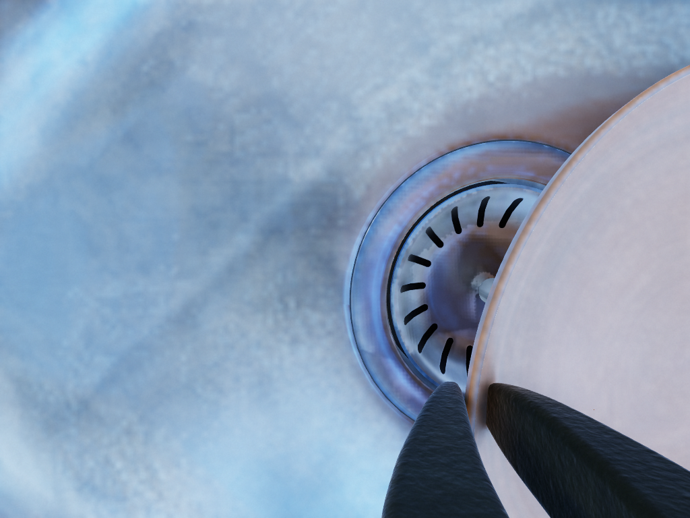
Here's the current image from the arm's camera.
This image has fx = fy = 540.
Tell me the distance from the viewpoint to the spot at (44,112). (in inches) 6.5 in
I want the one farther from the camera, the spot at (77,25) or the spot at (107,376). the spot at (107,376)
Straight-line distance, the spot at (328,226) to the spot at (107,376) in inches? 3.6 in
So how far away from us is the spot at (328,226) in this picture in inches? 7.4 in
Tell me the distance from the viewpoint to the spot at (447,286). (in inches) 8.6 in
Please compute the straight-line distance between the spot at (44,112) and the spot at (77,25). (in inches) 1.1 in
